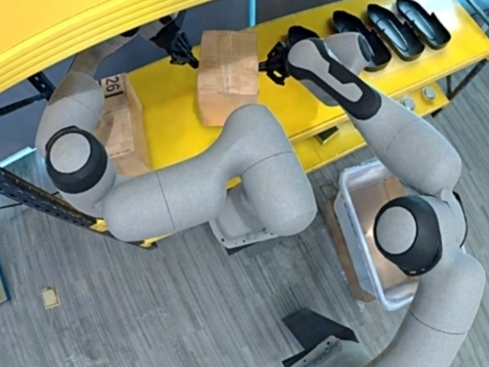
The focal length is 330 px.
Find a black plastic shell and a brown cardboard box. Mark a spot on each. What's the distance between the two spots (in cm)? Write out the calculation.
Black plastic shell: at (383, 16), depth ≈ 129.5 cm
Brown cardboard box: at (227, 52), depth ≈ 92.4 cm
Offset in the image plane ≈ 69.8 cm
Depth offset = 129.5 - 92.4 = 37.1 cm
Distance = √(offset in the image plane² + depth offset²) = √(69.8² + 37.1²) = 79.0 cm
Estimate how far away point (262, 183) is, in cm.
54.3
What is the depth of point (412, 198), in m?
0.435
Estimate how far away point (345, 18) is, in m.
1.279
